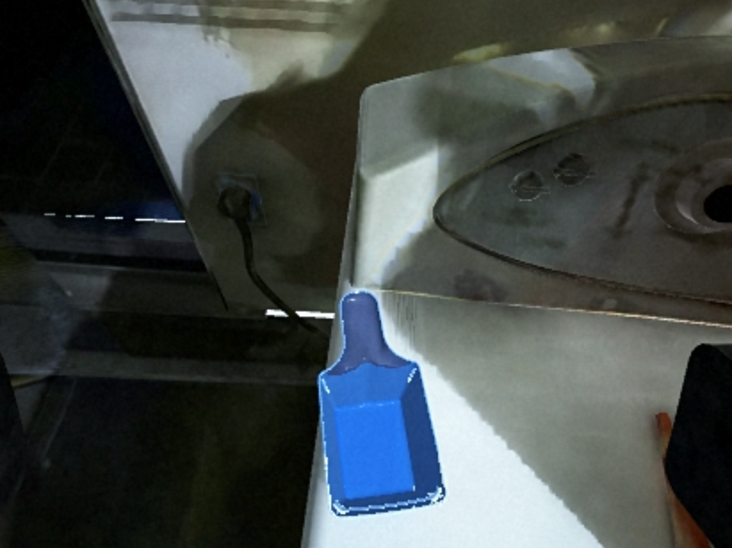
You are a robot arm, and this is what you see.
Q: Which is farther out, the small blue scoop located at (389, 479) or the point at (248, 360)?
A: the point at (248, 360)
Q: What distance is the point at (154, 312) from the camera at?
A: 1277mm
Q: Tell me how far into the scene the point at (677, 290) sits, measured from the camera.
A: 350mm
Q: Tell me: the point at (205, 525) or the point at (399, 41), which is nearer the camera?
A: the point at (399, 41)
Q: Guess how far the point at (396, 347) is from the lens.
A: 347mm
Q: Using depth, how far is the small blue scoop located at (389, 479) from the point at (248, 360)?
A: 989mm
